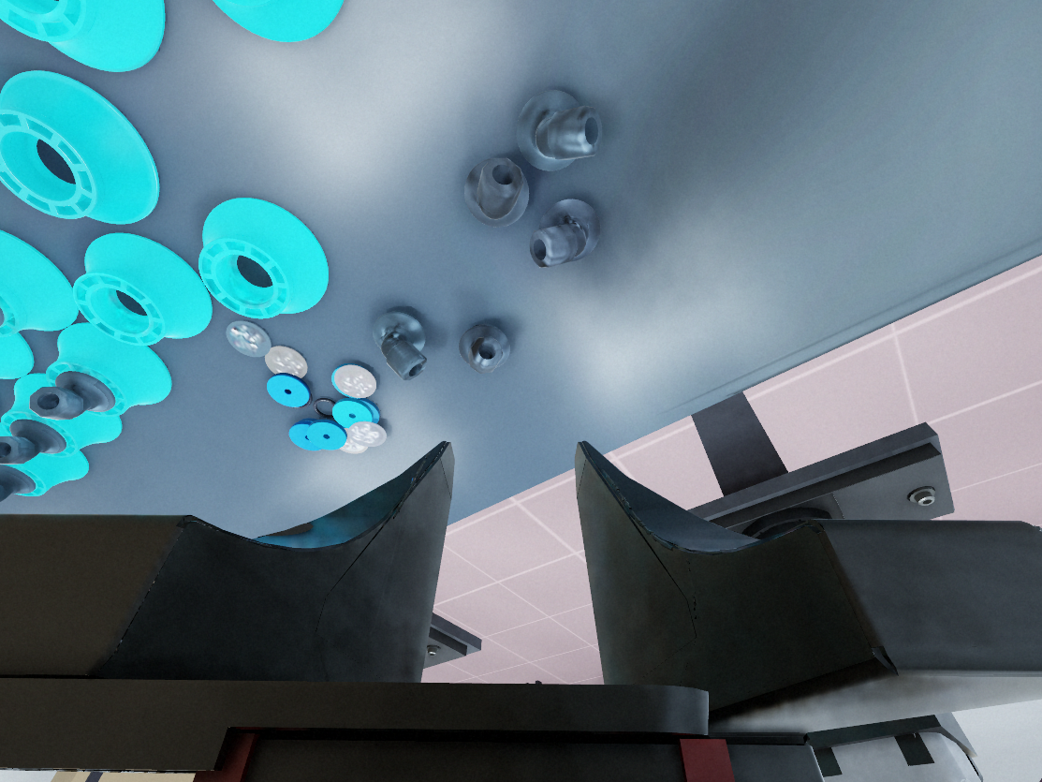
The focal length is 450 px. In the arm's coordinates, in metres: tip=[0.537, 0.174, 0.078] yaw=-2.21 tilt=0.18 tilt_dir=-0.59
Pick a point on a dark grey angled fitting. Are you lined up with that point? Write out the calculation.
Dark grey angled fitting: pixel (402, 335)
Going straight down, the gripper lands at: (520, 268)
Offset right in the picture: about -0.065 m
Offset up in the picture: about -0.032 m
Picture right, in the arm's axes = (cos(yaw), sin(yaw)) = (cos(-2.21), sin(-2.21)) = (-0.597, -0.803)
Picture up, in the arm's axes = (-sin(yaw), cos(yaw)) = (0.803, -0.597)
Move = offset right * picture right + offset up * picture up = -0.065 * (-0.597, -0.803) + (-0.032) * (0.803, -0.597) = (0.013, 0.071) m
New position = tip + move = (0.537, 0.174) + (0.013, 0.071) = (0.550, 0.245) m
Distance to move = sqrt(0.013^2 + 0.071^2) = 0.072 m
Lined up (within 0.02 m)? 0.072 >= 0.02, so no
